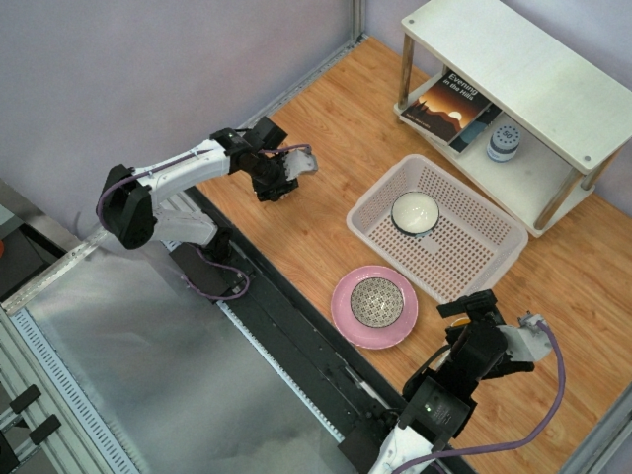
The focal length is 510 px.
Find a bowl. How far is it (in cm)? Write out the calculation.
Position in the image: (424, 217)
Endpoints: (390, 214), (439, 214)
Size in the image = 439 − 390 = 49 px
True size ≈ 12.1 cm
Depth = focal length × true size / size in the image = 510 × 12.1 / 49 = 125.9 cm
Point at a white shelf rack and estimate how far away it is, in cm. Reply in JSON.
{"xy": [516, 50], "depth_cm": 104.1}
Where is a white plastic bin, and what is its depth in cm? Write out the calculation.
Position in the image: (508, 242)
Endpoints: (377, 181), (499, 279)
Size in the image = √((499 − 377)² + (279 − 181)²) = 156 px
True size ≈ 35.3 cm
Depth = focal length × true size / size in the image = 510 × 35.3 / 156 = 115.4 cm
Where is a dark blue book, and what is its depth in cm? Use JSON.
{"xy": [476, 128], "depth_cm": 128.7}
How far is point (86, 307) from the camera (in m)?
1.25
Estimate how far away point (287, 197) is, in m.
1.34
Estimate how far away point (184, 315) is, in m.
1.22
